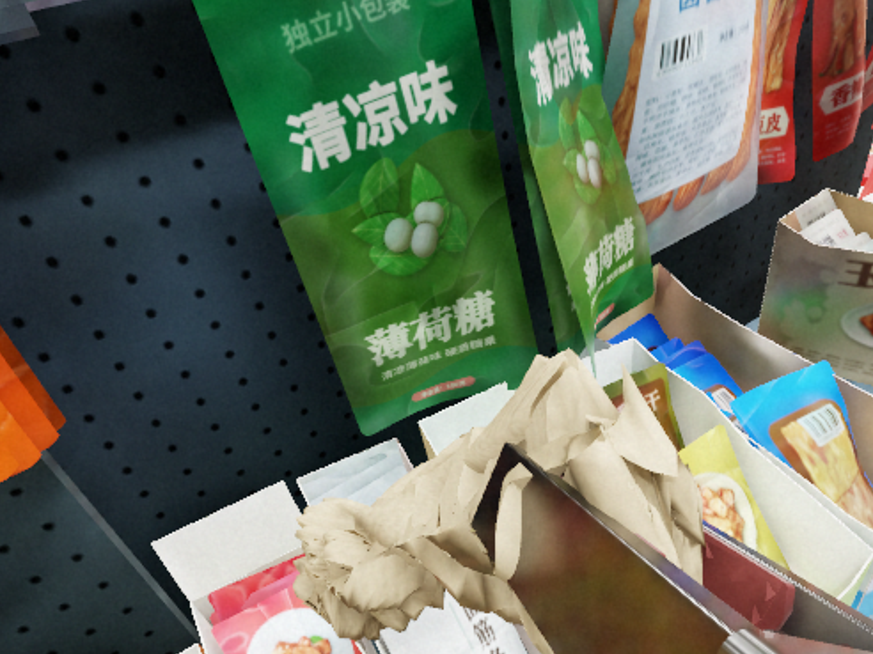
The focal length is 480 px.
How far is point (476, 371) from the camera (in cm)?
33.9
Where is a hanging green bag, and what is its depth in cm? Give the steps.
Location: (412, 288)
Edges: (273, 208), (494, 139)
Size in the image = sqrt((494 - 273)^2 + (208 - 139)^2) = 232 px
Actual size ≈ 13.0 cm
Depth = focal length * actual size / size in the image = 480 * 13.0 / 232 = 26.9 cm
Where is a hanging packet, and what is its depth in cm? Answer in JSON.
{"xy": [703, 109], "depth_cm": 31.5}
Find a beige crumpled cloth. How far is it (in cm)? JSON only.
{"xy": [563, 428], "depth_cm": 10.9}
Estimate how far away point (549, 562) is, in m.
0.085
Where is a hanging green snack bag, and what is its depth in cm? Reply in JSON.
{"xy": [616, 268], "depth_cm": 33.8}
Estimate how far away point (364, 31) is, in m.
0.227
